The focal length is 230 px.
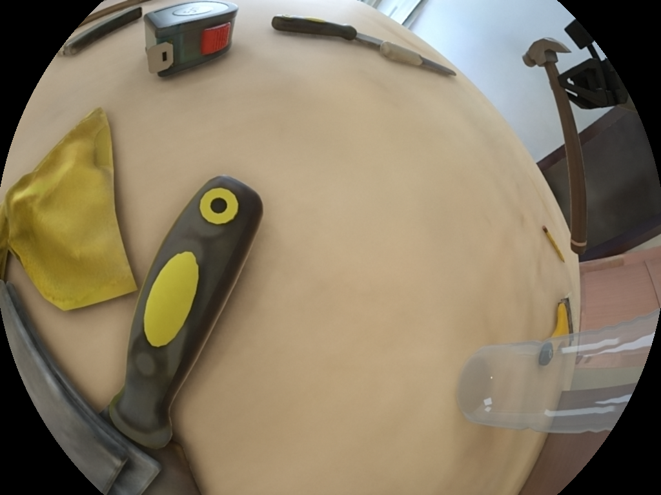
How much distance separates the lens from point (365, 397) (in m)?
0.093

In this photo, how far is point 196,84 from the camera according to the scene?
0.381 feet

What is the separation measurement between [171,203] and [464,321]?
0.603ft

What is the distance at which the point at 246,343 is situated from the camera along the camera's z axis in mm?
84

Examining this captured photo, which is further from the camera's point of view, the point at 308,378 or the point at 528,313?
the point at 528,313

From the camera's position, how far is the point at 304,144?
13.0 cm

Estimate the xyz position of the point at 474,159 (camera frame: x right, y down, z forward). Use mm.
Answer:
(172, -105, 225)

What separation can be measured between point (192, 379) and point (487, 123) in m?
0.534

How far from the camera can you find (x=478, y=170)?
0.218m

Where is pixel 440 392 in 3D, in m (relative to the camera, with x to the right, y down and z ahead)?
(0.065, 0.086, 0.108)

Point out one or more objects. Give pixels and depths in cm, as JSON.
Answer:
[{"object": "hammer", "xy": [577, 222], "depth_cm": 18.9}, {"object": "tape measure", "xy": [190, 46], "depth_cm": 9.9}, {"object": "putty knife", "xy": [193, 274], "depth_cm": 6.4}, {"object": "clear bottle", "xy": [503, 389], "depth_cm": 7.9}, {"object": "yellow cloth rag", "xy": [71, 263], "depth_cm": 5.4}]

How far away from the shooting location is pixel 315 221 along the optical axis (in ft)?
0.376

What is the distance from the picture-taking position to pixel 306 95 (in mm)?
148

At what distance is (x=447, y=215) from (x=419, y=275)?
0.063 m

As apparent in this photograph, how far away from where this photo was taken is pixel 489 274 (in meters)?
0.160

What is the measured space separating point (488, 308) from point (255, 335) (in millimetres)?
166

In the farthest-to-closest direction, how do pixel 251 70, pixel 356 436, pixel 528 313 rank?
1. pixel 528 313
2. pixel 251 70
3. pixel 356 436
